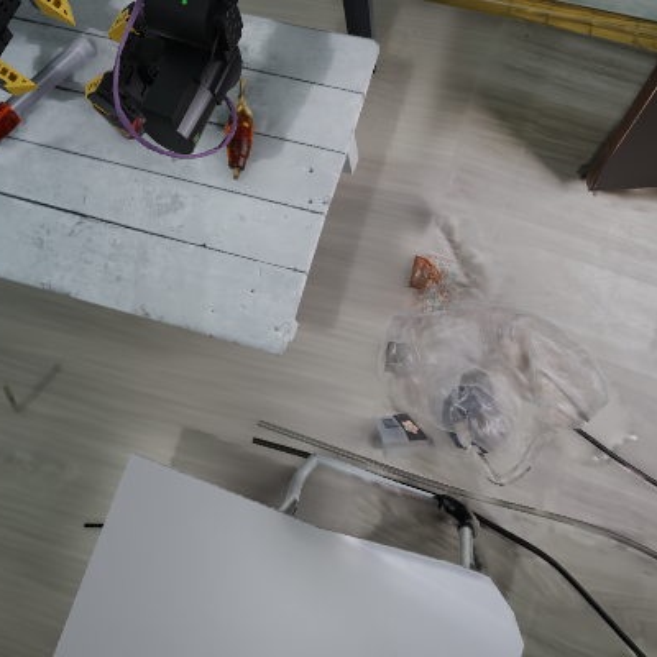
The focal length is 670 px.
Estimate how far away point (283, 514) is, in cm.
95.4
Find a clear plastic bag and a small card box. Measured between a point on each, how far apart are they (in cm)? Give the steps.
Clear plastic bag: at (496, 353), depth ~ 111.7 cm
Small card box: at (404, 432), depth ~ 116.0 cm
Gap across the image ~ 20.2 cm
Depth gap = 116.0 - 111.7 = 4.3 cm
Straight-line distance = sqrt(gap across the image**2 + depth gap**2) = sqrt(20.2**2 + 4.3**2) = 20.7 cm
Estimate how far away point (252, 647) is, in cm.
92.4
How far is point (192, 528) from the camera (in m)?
0.968
